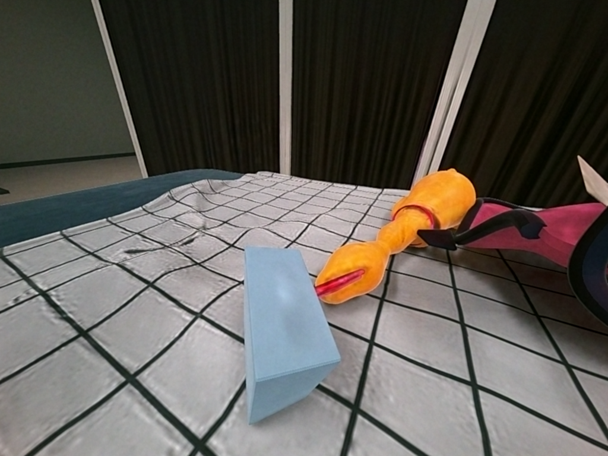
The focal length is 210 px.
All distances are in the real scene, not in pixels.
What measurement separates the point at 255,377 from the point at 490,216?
27.8 centimetres

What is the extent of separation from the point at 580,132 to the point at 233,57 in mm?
889

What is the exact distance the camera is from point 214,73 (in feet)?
2.247

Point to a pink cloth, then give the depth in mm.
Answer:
(553, 229), 86 mm

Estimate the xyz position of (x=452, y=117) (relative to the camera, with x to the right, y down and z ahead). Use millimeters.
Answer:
(332, -248, 474)

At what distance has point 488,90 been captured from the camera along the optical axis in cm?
44.3

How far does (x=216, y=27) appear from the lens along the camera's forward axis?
0.637 metres

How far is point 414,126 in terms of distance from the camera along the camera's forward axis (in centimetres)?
51.4

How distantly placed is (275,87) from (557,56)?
2.210 ft

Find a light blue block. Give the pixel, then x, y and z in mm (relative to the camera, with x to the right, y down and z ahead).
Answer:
(274, 282), at (-11, 19, 75)

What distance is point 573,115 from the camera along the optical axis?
0.417 m

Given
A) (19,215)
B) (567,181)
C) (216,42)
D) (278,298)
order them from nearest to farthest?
(278,298), (19,215), (567,181), (216,42)

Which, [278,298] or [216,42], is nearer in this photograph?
[278,298]

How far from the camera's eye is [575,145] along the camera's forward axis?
0.433 meters

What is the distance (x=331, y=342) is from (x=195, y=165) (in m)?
0.889

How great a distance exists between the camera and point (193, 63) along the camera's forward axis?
0.668 m

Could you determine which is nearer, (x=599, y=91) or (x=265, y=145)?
(x=599, y=91)

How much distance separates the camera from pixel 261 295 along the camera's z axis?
68 mm

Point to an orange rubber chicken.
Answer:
(434, 205)

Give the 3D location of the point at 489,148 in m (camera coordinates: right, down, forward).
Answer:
(0.425, -0.183, 0.484)
